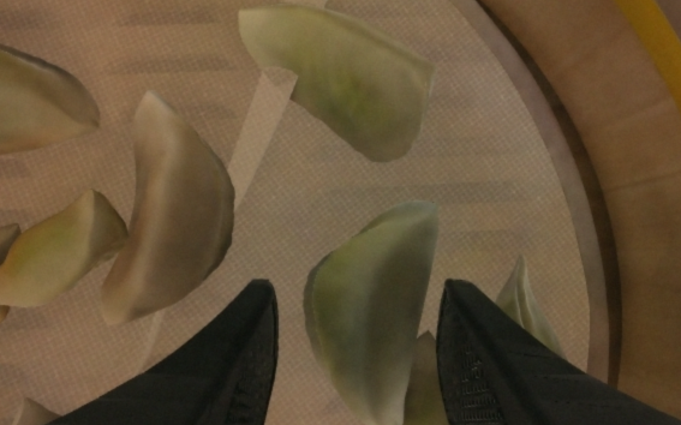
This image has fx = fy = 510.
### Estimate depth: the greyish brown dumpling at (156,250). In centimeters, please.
11.7 centimeters

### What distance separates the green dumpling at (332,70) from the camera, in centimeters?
12.7 centimeters

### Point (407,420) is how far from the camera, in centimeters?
13.0 centimeters

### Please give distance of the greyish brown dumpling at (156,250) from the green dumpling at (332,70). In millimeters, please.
61 millimeters

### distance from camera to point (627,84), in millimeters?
119 millimeters

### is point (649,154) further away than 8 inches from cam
No

